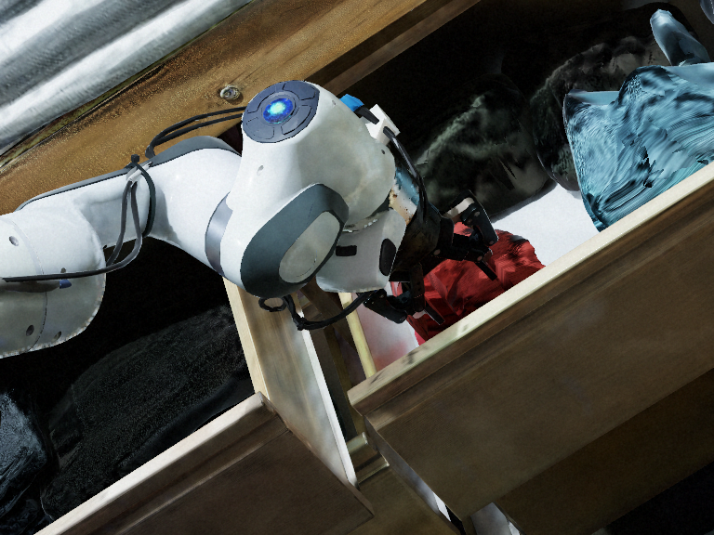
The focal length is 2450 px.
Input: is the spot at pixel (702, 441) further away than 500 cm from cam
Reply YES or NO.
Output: NO
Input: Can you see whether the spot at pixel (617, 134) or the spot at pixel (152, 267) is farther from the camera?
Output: The spot at pixel (152, 267)
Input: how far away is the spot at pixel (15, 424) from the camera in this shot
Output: About 256 cm
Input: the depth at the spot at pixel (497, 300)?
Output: About 218 cm
